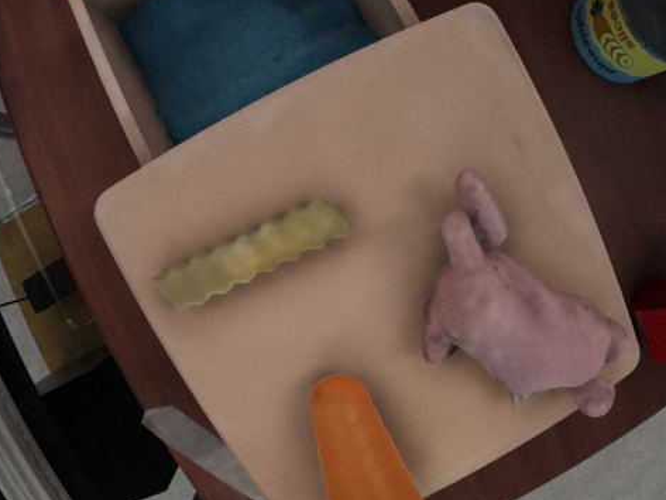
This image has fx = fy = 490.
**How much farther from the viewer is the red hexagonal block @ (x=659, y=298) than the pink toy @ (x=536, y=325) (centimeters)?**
approx. 11.7 centimetres

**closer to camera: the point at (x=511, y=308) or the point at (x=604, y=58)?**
the point at (x=511, y=308)

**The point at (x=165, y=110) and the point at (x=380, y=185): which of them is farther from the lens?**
the point at (x=165, y=110)

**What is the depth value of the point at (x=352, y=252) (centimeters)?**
approx. 15.5 centimetres

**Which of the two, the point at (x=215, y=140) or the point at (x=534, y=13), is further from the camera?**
the point at (x=534, y=13)

